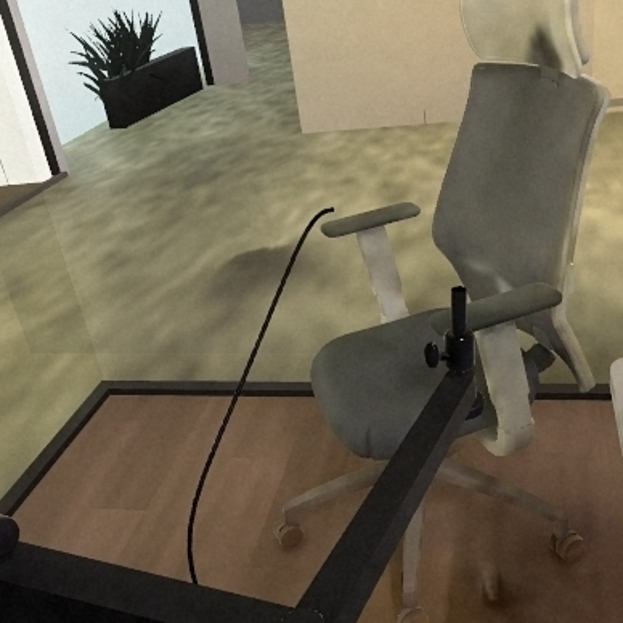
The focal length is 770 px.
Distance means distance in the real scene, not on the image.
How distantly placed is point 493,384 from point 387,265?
0.544 meters

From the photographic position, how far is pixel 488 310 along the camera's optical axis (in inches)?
50.22

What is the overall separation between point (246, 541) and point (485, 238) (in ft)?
2.965

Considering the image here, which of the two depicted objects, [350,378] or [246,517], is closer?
[350,378]

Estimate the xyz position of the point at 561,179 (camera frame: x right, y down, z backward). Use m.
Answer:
(0.458, -0.242, -1.399)

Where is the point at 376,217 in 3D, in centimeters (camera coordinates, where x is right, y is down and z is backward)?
(14.9, -21.3, -174.5)

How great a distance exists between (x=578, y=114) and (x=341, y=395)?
2.257 ft

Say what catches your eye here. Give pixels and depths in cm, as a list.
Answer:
- chair (549,124): 146.2 cm

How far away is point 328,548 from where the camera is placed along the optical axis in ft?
5.784

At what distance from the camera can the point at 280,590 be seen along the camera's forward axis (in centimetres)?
167.3

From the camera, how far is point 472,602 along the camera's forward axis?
1.562 meters

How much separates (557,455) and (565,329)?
2.040 ft

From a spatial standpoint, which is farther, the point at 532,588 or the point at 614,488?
the point at 614,488

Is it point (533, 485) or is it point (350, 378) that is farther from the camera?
point (533, 485)

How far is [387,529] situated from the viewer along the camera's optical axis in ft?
1.453

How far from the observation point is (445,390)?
554 mm

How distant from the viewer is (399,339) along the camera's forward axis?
67.28 inches

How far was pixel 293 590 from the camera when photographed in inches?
65.64
